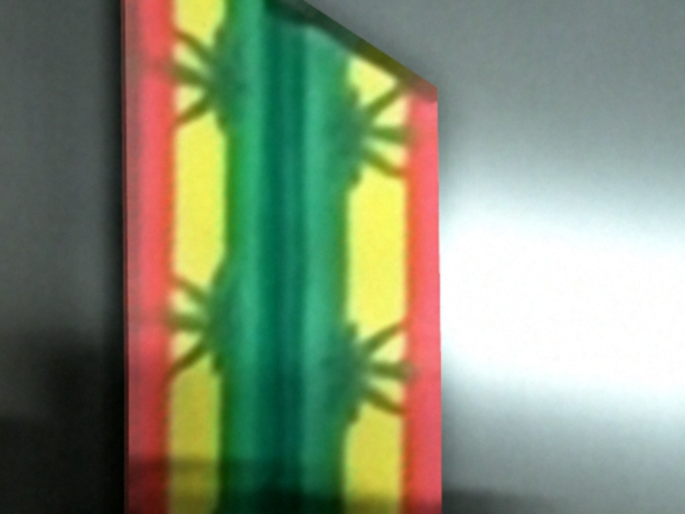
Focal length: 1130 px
The distance between the lens and the spot at pixel (415, 222) is 6.2 inches.
From where the picture was taken, the spot at pixel (441, 165) is about 6.5 inches away.
The z-distance from the camera to the spot at pixel (142, 373) is 5.7 inches.
The spot at pixel (544, 41) has a depth from the camera of 6.6 inches.
Seen from the camera, the spot at pixel (50, 95) lies at a depth of 6.5 inches.
In the real scene, the spot at pixel (506, 325) and the spot at pixel (441, 165) are separated by 1.0 inches, point to point.
Seen from the camera, the spot at pixel (506, 325) lies at a depth of 6.5 inches.
